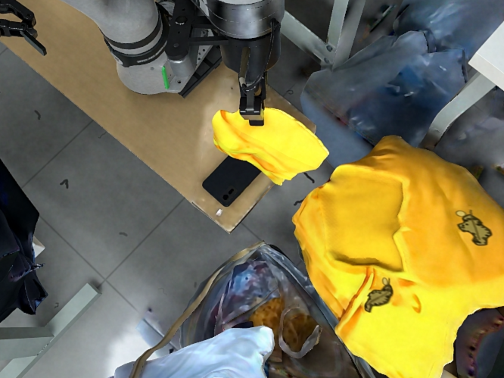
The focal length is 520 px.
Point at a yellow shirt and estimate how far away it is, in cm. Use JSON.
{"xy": [383, 320], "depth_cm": 97.5}
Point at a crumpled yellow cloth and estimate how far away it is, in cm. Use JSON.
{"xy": [289, 144], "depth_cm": 78.4}
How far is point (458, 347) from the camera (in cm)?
103.7
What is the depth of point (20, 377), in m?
1.47
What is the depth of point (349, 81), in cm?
147.9
